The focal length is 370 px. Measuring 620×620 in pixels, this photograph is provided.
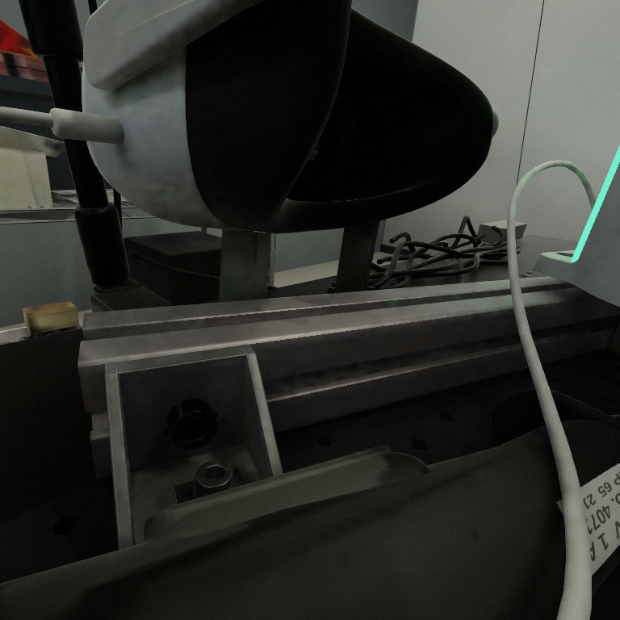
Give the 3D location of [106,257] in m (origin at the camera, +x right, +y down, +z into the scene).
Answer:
(-0.125, -0.032, 0.228)

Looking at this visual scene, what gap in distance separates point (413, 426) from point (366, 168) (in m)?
0.181

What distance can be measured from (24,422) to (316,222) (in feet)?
0.503

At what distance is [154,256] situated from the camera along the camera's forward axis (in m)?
1.233

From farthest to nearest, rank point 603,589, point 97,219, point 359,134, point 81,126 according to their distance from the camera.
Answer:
point 359,134
point 97,219
point 81,126
point 603,589

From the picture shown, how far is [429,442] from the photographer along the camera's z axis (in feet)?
0.467

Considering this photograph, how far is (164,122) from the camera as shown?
0.108 meters

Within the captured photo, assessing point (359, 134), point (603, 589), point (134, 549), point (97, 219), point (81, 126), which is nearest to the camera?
point (134, 549)

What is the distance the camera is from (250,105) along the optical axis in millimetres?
87

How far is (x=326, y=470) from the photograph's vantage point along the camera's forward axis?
0.085m

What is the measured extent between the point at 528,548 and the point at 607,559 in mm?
23

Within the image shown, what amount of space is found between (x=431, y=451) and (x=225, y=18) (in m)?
0.143

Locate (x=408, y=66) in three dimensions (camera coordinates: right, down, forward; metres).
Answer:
(0.054, -0.132, 0.201)

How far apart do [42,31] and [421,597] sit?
0.256m

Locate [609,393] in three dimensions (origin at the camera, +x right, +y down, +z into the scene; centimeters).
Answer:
(15.2, 4.2, 18.9)

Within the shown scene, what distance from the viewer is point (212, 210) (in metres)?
0.131

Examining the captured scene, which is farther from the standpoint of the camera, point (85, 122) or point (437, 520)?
point (85, 122)

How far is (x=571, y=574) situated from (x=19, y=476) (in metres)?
0.154

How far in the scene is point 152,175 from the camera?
0.415ft

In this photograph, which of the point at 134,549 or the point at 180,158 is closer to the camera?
the point at 134,549

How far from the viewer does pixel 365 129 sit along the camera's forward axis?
0.255m

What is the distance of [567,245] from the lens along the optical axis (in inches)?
33.33

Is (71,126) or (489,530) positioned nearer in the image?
(489,530)
